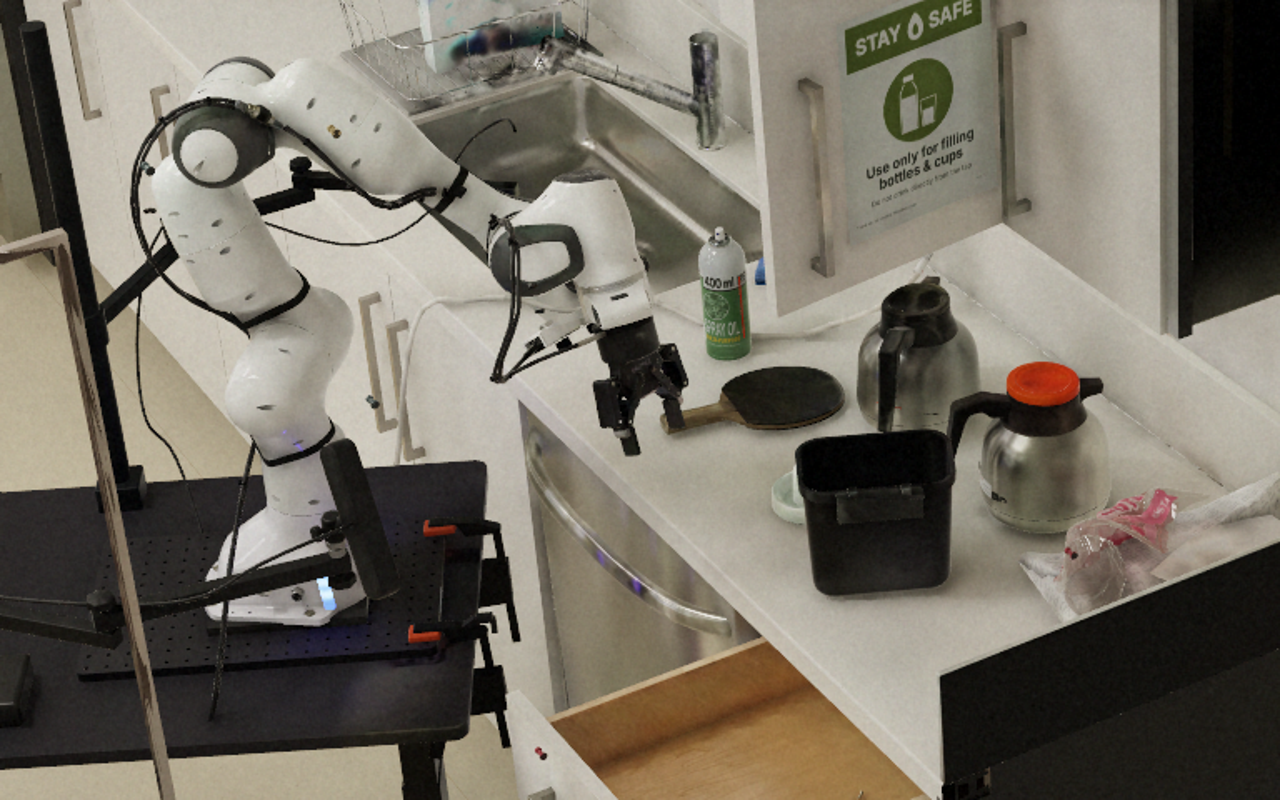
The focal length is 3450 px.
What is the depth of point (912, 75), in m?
3.861
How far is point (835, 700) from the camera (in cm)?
410.6
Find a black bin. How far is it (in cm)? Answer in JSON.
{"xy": [864, 515], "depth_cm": 413.8}
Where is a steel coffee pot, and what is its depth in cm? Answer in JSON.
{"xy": [1047, 482], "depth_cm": 427.1}
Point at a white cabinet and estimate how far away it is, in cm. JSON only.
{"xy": [1055, 144], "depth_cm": 386.7}
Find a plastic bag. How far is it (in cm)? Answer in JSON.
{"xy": [1087, 575], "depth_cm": 405.3}
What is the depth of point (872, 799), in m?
4.160
